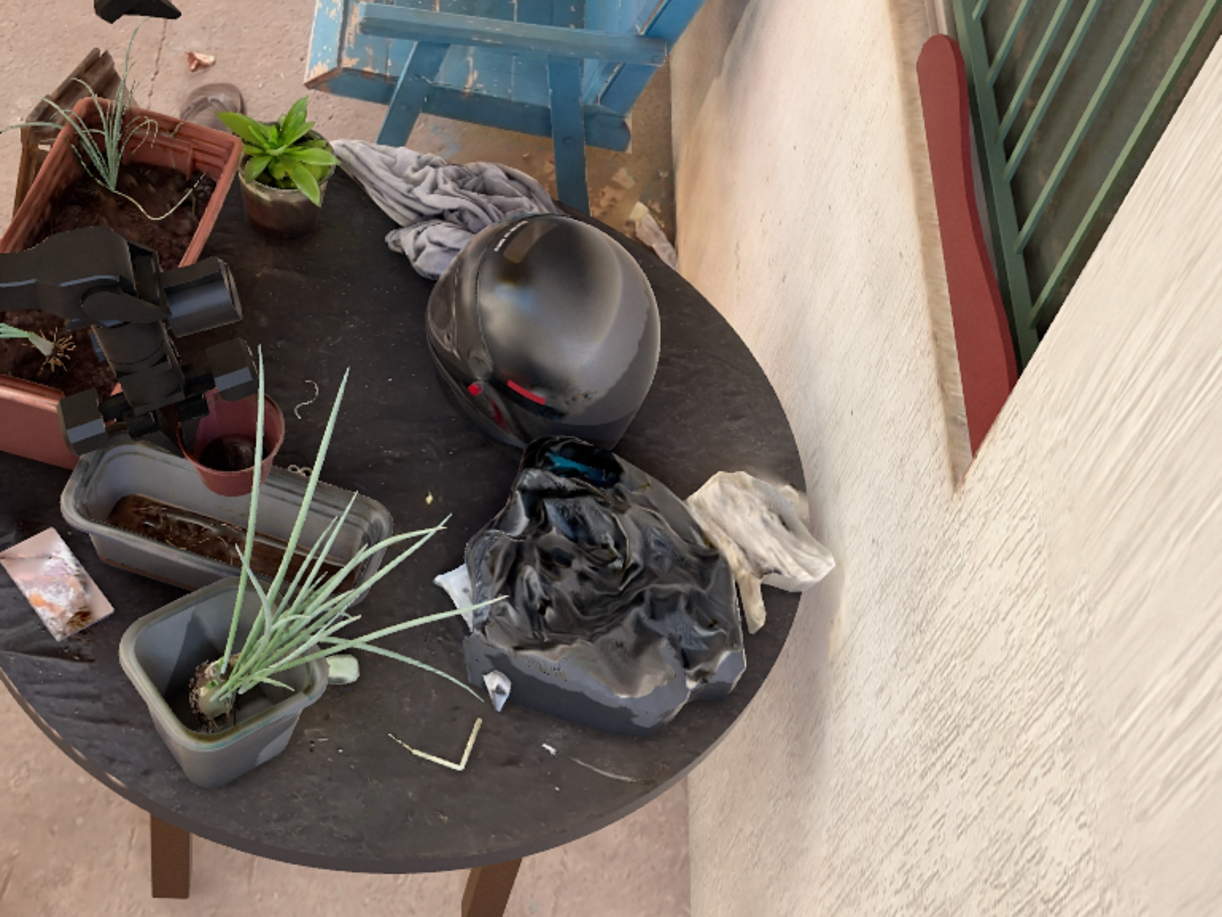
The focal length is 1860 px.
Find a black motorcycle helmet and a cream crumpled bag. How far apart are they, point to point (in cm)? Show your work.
Black motorcycle helmet: pixel (586, 347), depth ~ 201.4 cm
Cream crumpled bag: pixel (750, 521), depth ~ 210.2 cm
Offset in the image plane ~ 26.5 cm
Depth offset = 210.2 - 201.4 = 8.8 cm
Total distance = sqrt(offset in the image plane**2 + depth offset**2) = sqrt(26.5**2 + 8.8**2) = 27.9 cm
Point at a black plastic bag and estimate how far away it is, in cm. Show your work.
Pixel: (583, 620)
Edges: (480, 530), (734, 684)
Span in the image = sqrt((734 - 480)**2 + (684 - 530)**2) = 297 px
Physical span ~ 31.6 cm
Distance = focal length * physical span / span in the image = 1860 * 31.6 / 297 = 197.9 cm
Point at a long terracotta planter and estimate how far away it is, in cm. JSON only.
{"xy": [85, 169], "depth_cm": 218.4}
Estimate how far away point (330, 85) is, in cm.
300.5
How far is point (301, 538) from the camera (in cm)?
201.2
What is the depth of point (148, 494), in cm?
201.7
